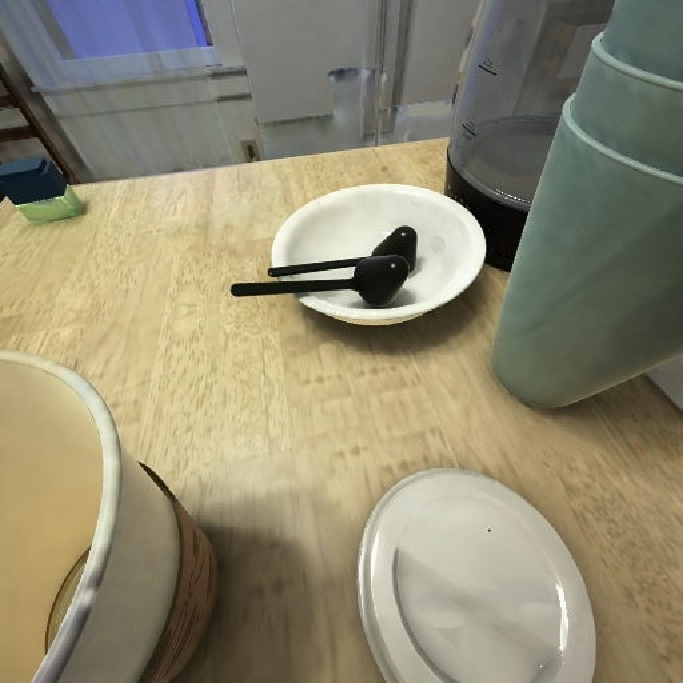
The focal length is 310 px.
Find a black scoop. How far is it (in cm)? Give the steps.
Position in the image: (387, 279)
Endpoints: (231, 292), (406, 279)
Apparent size = sqrt((406 - 231)**2 + (292 - 279)**2) = 175 px
Actual size ~ 10.0 cm
Distance = focal length * actual size / apparent size = 310 * 10.0 / 175 = 17.7 cm
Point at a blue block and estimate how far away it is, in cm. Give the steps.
Position in the image: (35, 183)
Endpoints: (16, 207), (61, 174)
Apparent size = sqrt((61 - 16)**2 + (207 - 174)**2) = 56 px
Actual size ~ 5.0 cm
Distance = focal length * actual size / apparent size = 310 * 5.0 / 56 = 27.7 cm
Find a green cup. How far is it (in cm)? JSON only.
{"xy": [648, 100], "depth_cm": 7.1}
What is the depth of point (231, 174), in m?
0.356
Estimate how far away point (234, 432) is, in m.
0.174
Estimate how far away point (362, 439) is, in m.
0.169
